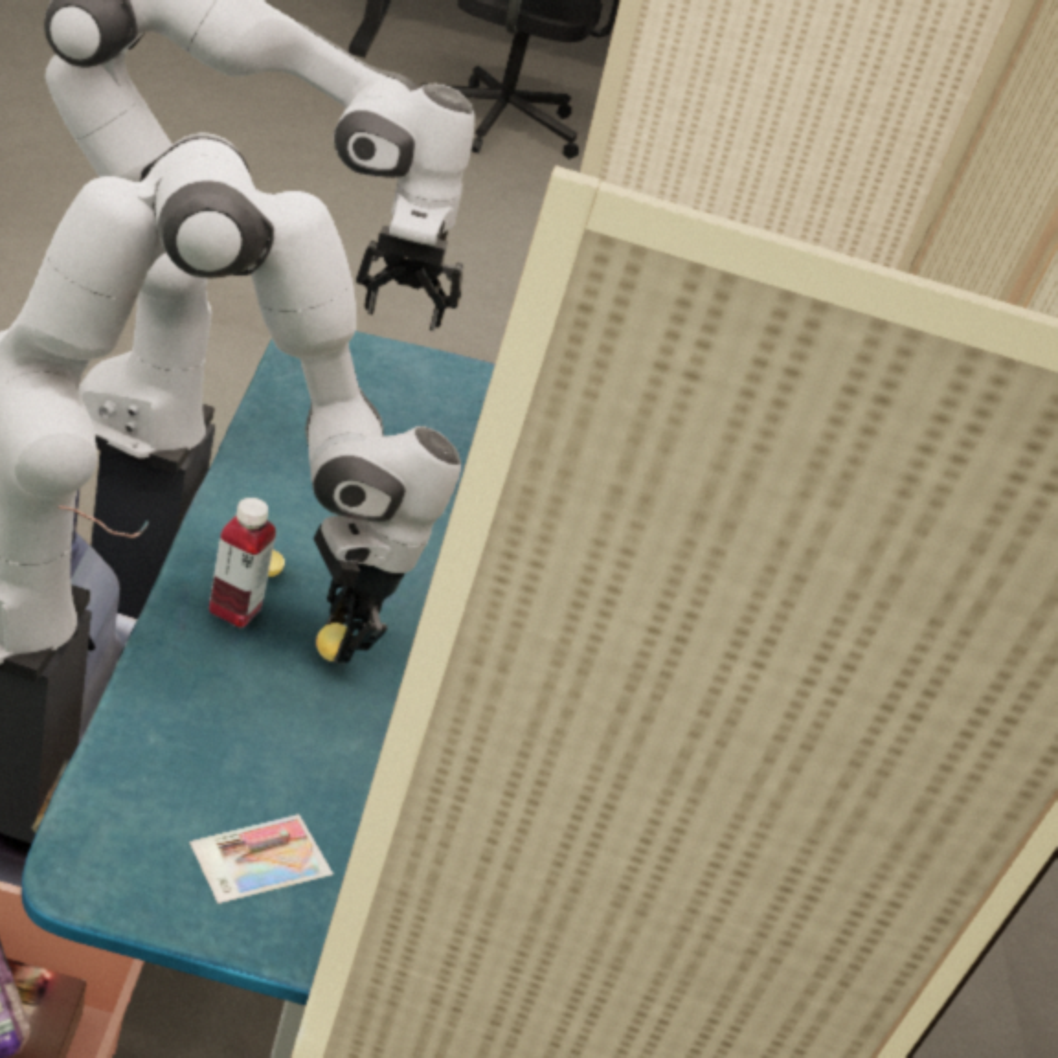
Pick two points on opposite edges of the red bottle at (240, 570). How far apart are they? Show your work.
Real span ≈ 7.4 cm
Edge pixels: (214, 566), (267, 576)
Span in the image = √((267 - 214)² + (576 - 566)²) = 54 px
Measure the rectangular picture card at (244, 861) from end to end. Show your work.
Real span ≈ 14.0 cm
Edge pixels: (204, 872), (315, 844)
Span in the image = √((315 - 204)² + (872 - 844)²) = 114 px
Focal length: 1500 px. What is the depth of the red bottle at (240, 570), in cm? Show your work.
Distance = focal length · real span / span in the image = 1500 · 7.4 / 54 = 205.6 cm
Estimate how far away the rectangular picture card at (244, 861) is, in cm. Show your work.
Distance = focal length · real span / span in the image = 1500 · 14.0 / 114 = 184.2 cm
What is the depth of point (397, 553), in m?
1.88
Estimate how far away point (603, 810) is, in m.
1.29
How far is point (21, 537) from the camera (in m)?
1.81
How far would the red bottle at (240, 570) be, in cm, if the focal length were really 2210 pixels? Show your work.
Distance = focal length · real span / span in the image = 2210 · 7.4 / 54 = 302.9 cm
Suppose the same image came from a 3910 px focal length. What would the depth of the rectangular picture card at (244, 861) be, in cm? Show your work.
Distance = focal length · real span / span in the image = 3910 · 14.0 / 114 = 480.2 cm
